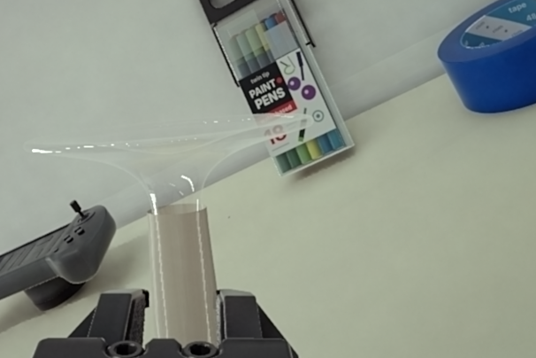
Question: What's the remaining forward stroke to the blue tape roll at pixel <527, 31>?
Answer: About 38 centimetres

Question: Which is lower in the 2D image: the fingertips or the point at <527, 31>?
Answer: The fingertips

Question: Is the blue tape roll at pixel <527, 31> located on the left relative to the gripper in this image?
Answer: No

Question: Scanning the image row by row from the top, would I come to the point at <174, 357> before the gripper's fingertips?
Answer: No

